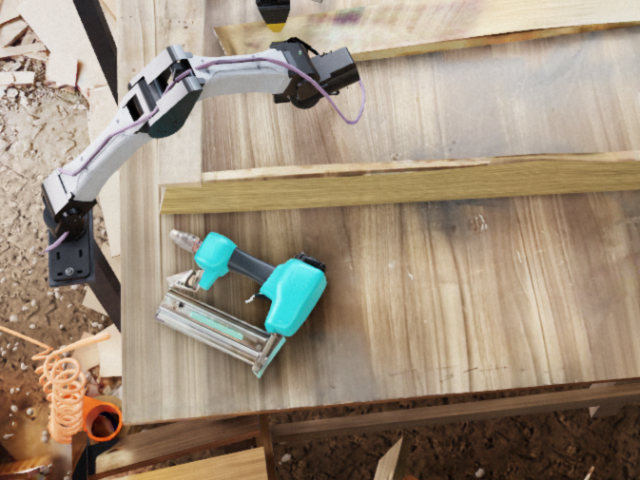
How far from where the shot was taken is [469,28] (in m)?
2.19

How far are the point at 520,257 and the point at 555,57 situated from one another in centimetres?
41.3

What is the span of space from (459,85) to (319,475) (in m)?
1.01

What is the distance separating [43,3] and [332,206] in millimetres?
1373

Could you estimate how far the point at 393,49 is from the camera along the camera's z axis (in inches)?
86.18

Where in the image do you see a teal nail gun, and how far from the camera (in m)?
(296, 293), 1.962 m

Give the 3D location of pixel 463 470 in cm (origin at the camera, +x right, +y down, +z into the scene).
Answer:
(33.1, 53.2, 269.3)

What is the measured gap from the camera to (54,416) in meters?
2.28

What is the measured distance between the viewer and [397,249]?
206.2 cm

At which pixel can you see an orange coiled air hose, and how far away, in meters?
(68, 408), 2.419 meters

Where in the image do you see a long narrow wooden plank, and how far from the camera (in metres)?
(583, 177), 2.042 metres

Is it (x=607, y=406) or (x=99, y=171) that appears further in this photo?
(x=607, y=406)

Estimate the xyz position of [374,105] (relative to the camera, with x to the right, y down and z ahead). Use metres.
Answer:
(0.101, -0.250, 2.173)

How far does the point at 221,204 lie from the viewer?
207.9cm

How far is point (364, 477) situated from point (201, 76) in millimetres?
1222

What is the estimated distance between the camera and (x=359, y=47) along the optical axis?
2189 millimetres

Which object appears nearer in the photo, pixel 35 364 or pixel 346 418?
pixel 346 418

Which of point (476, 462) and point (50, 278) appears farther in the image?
point (476, 462)

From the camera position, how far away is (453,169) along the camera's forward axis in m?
2.01

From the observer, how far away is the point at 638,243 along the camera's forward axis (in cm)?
204.5
